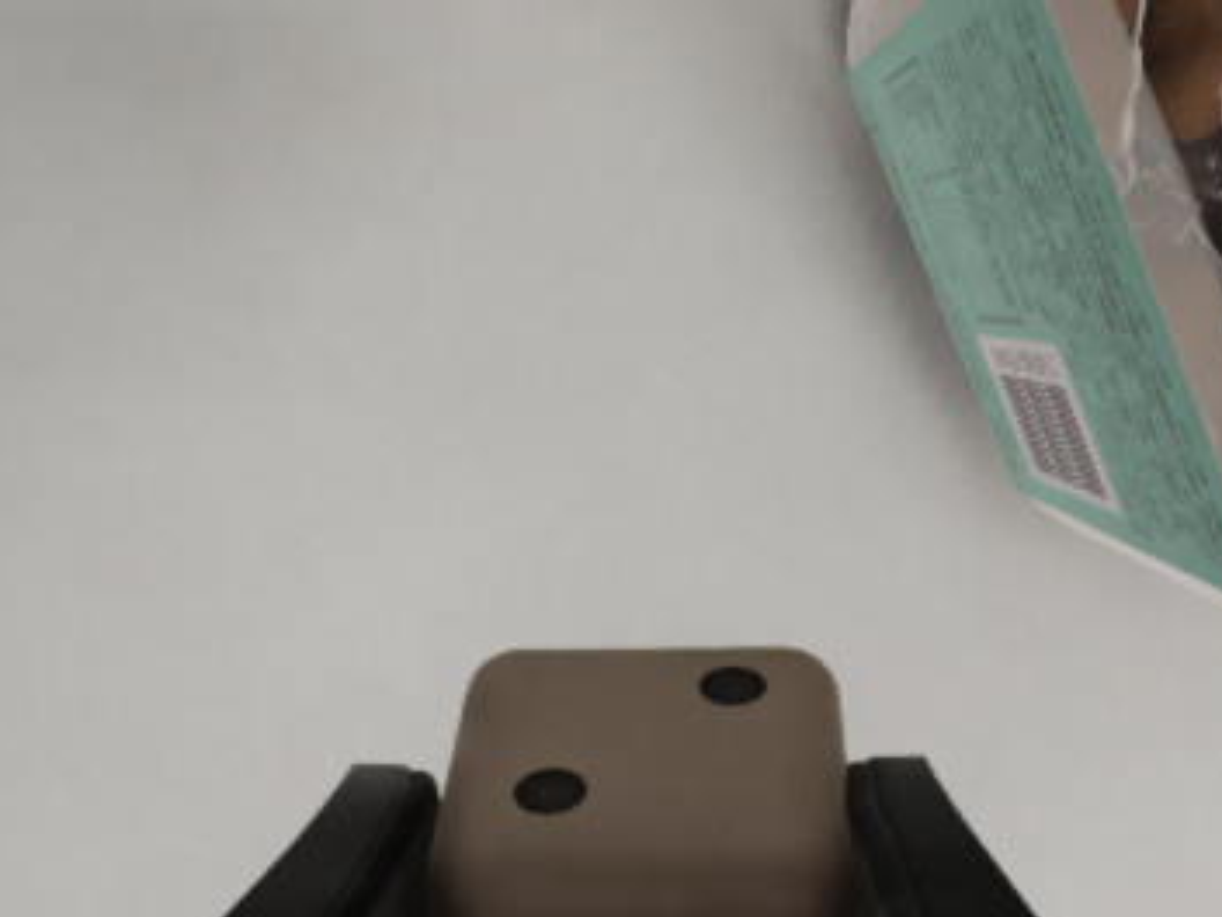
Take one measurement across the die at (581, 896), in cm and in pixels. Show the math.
True span ≈ 2.9 cm
Opposite edges: (427, 896), (856, 896)
Span in pixels = 856 - 427 = 429 px
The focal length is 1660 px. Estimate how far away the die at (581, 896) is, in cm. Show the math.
Distance = focal length * true span / span in pixels = 1660 * 2.9 / 429 = 11.2 cm
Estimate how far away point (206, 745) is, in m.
0.25
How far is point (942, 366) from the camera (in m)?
0.24
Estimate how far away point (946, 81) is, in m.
0.17
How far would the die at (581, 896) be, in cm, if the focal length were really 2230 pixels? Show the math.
Distance = focal length * true span / span in pixels = 2230 * 2.9 / 429 = 15.1 cm
